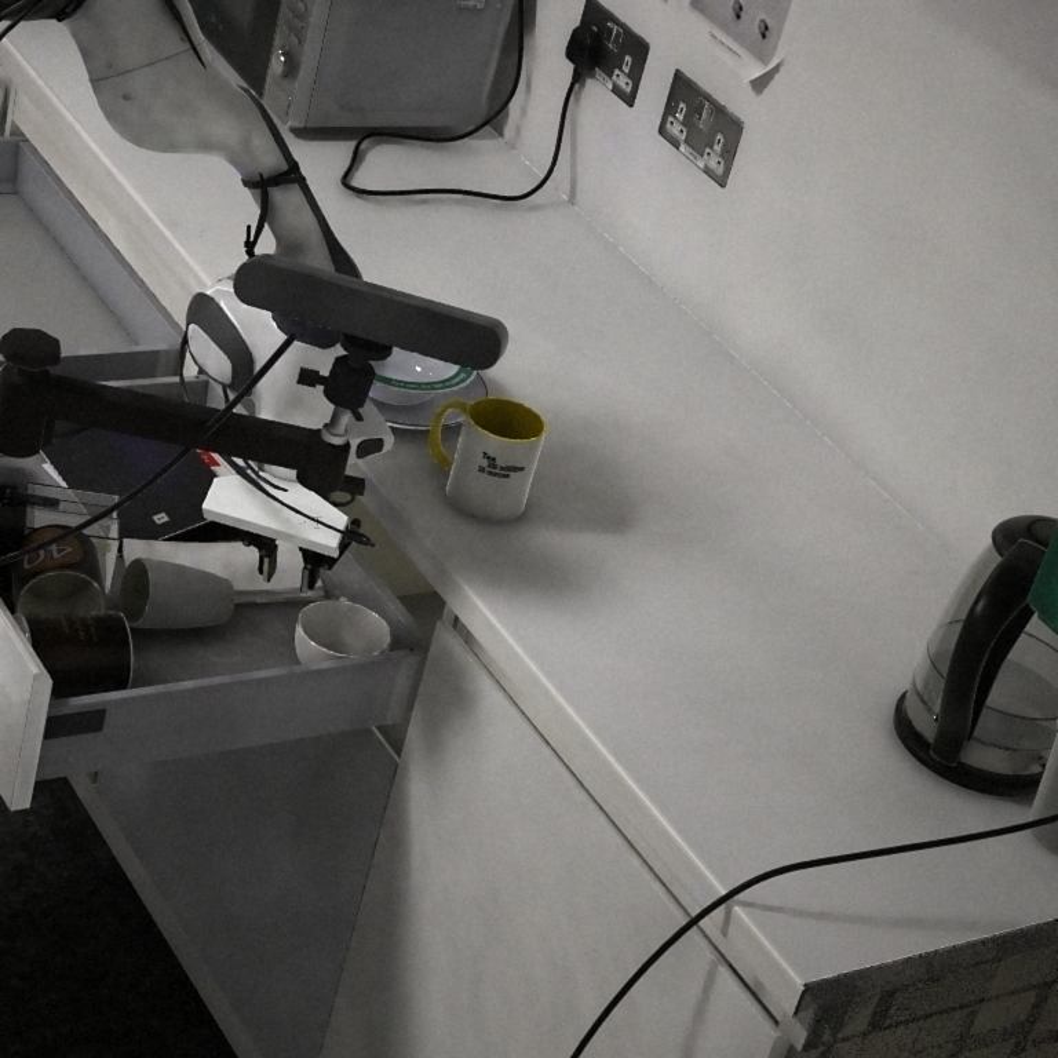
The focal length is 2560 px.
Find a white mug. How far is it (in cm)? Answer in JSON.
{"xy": [510, 447], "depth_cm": 251.7}
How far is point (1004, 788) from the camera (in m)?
2.36
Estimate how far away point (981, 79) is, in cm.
261.5
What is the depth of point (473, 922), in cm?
250.5
